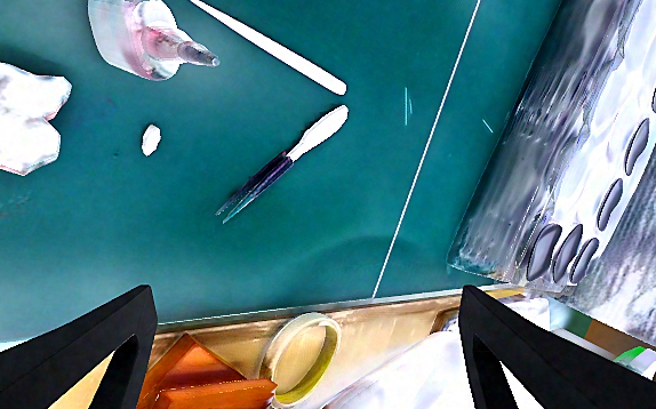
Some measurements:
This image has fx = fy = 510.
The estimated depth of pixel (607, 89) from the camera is 0.59 m.
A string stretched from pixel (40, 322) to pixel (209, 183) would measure 0.13 m.
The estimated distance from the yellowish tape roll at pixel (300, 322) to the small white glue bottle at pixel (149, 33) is 0.29 m.
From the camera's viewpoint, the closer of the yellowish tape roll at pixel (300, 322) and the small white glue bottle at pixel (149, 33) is the small white glue bottle.
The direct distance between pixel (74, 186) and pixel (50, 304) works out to 0.07 m.
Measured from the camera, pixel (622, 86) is 0.62 m away.
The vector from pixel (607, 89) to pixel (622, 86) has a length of 0.05 m.
